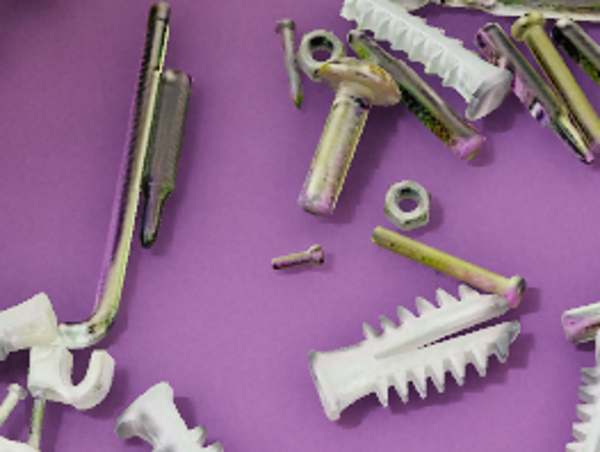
Estimate the distance between the camera and point (x=7, y=316). Report lengths in inches. 24.6 inches
Distance of point (x=327, y=131) from the lens? Report lengths in inches. 25.1 inches
Quick check: how far is point (x=425, y=220) from point (x=418, y=99)? Report lengths in inches. 0.8 inches
Camera distance of point (x=423, y=119)? Report lengths in inches. 25.3 inches
What's the distance to point (x=160, y=21) from the camera position? Report lengths in inches. 25.7 inches
